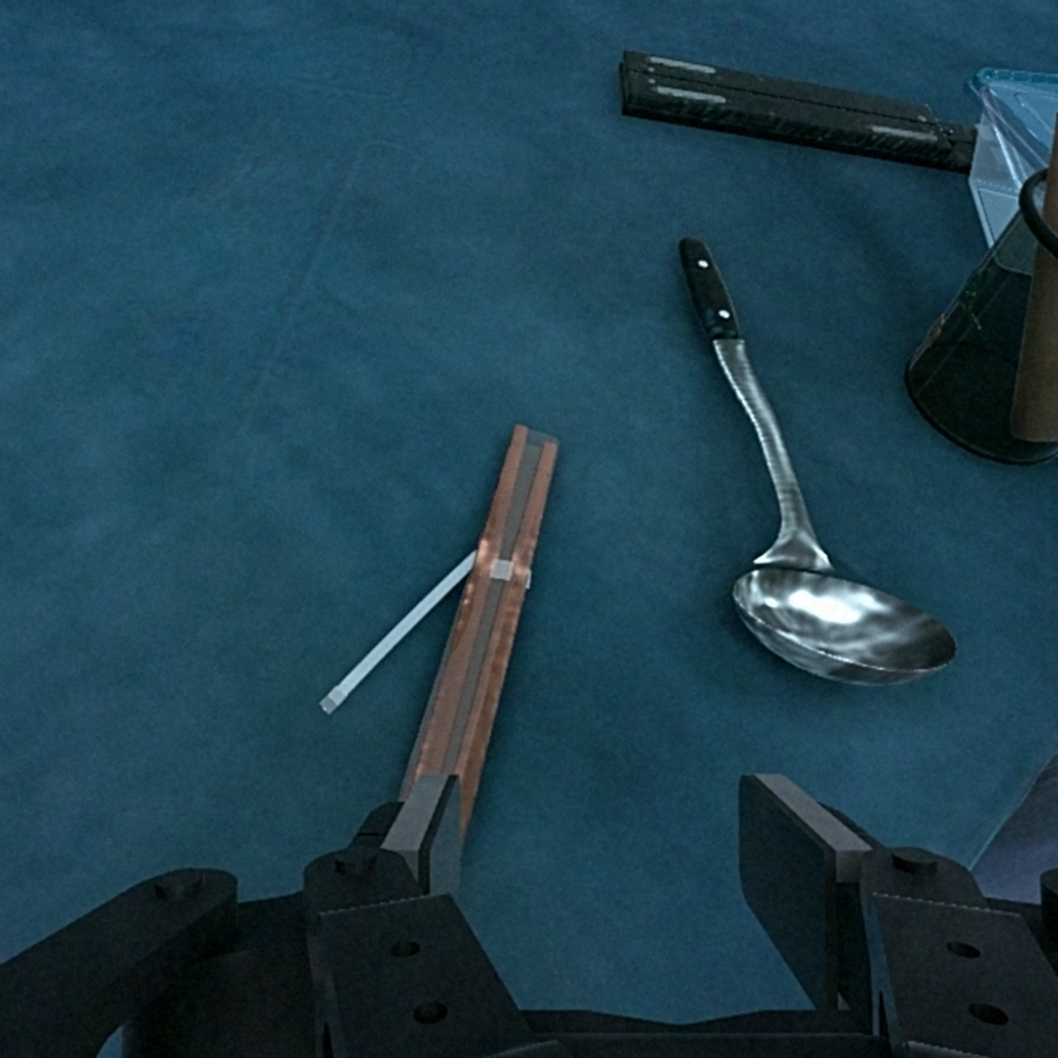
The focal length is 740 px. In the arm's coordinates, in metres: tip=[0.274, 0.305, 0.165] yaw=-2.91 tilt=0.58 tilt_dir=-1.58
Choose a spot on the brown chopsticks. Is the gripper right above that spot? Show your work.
Brown chopsticks: at (471, 696)
Spot straight below the gripper: (517, 914)
Error right in the image ≈ -0.016 m
Error up in the image ≈ 0.061 m
Image right, in the arm's axes = (cos(yaw), sin(yaw)) = (cos(-2.91), sin(-2.91)) = (-0.973, -0.230)
Image up, in the arm's axes = (-sin(yaw), cos(yaw)) = (0.230, -0.973)
Move = error right × image right + error up × image up = -0.016 × (-0.973, -0.230) + 0.061 × (0.230, -0.973) = (0.030, -0.056) m
Goal = tip + move = (0.274, 0.305) + (0.030, -0.056) = (0.304, 0.249) m
Length of the move = √(0.030² + (-0.056)²) = 0.064 m
Lined up (within 0.02 m)? 0.064 ≥ 0.02, so no
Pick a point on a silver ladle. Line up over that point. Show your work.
Silver ladle: at (862, 625)
Spot straight below the gripper: (517, 914)
Error right in the image ≈ 0.129 m
Error up in the image ≈ 0.099 m
Image right, in the arm's axes = (cos(yaw), sin(yaw)) = (cos(-2.91), sin(-2.91)) = (-0.973, -0.230)
Image up, in the arm's axes = (-sin(yaw), cos(yaw)) = (0.230, -0.973)
Move = error right × image right + error up × image up = 0.129 × (-0.973, -0.230) + 0.099 × (0.230, -0.973) = (-0.103, -0.126) m
Goal = tip + move = (0.274, 0.305) + (-0.103, -0.126) = (0.171, 0.179) m
Length of the move = √((-0.103)² + (-0.126)²) = 0.163 m
Already lined up (within 0.02 m)? 0.163 ≥ 0.02, so no
